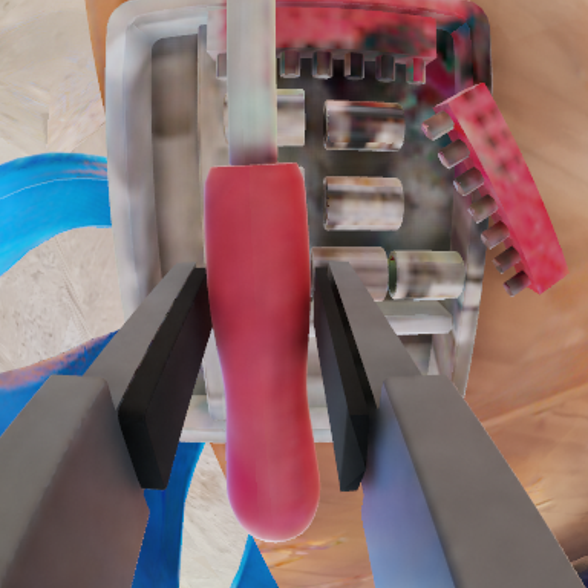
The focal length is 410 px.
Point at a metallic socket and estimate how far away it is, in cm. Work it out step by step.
Position in the image: (435, 267)
Endpoints: (426, 251), (426, 298)
Apparent size = 298 - 251 = 47 px
Actual size ≈ 1.4 cm
Distance = focal length × actual size / apparent size = 410 × 1.4 / 47 = 12.2 cm
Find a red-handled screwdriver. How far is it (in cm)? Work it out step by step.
Position in the image: (273, 444)
Endpoints: (205, 261), (309, 256)
Apparent size = √((309 - 205)² + (261 - 256)²) = 104 px
Actual size ≈ 1.7 cm
Distance = focal length × actual size / apparent size = 410 × 1.7 / 104 = 6.7 cm
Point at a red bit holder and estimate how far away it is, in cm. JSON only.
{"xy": [519, 212], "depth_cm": 10.3}
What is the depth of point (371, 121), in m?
0.104
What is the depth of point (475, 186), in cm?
10.3
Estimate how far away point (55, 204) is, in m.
0.214
